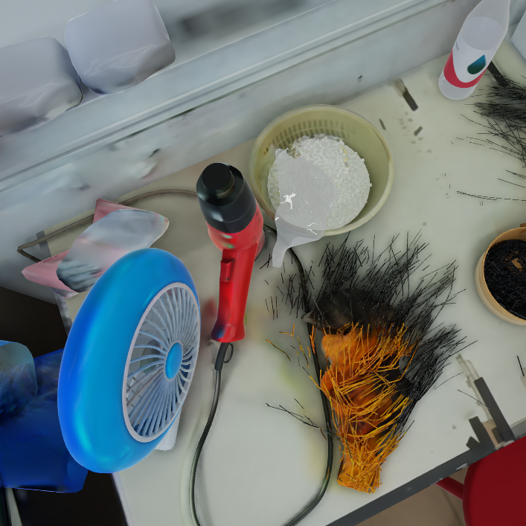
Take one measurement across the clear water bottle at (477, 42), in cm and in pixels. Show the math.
Physical span ≈ 6.1 cm
Edge pixels: (459, 34), (496, 51)
Apparent span = sqrt((496 - 459)^2 + (51 - 34)^2) = 41 px
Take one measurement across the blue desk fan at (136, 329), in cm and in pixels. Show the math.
Physical span ≈ 23.7 cm
Edge pixels: (100, 473), (157, 248)
Apparent span = sqrt((157 - 100)^2 + (473 - 248)^2) = 232 px
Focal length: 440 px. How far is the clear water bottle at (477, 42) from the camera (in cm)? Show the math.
Depth = focal length * physical span / apparent span = 440 * 6.1 / 41 = 65.5 cm
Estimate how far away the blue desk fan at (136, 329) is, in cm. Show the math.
Depth = focal length * physical span / apparent span = 440 * 23.7 / 232 = 44.9 cm
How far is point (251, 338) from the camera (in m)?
0.661
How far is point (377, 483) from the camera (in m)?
0.590
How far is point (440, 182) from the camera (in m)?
0.721
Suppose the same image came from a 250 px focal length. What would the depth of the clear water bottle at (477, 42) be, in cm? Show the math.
Depth = focal length * physical span / apparent span = 250 * 6.1 / 41 = 37.2 cm
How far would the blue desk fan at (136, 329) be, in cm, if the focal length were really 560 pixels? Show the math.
Depth = focal length * physical span / apparent span = 560 * 23.7 / 232 = 57.2 cm
